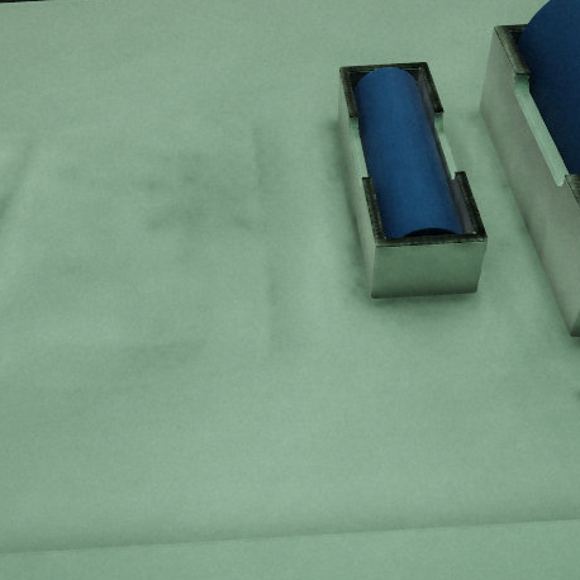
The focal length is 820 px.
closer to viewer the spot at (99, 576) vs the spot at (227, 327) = the spot at (99, 576)
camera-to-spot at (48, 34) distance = 208 mm
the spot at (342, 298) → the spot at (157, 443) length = 42 mm
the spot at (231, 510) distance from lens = 118 mm
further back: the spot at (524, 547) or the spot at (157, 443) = the spot at (157, 443)
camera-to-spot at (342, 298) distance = 145 mm
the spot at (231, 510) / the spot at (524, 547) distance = 41 mm
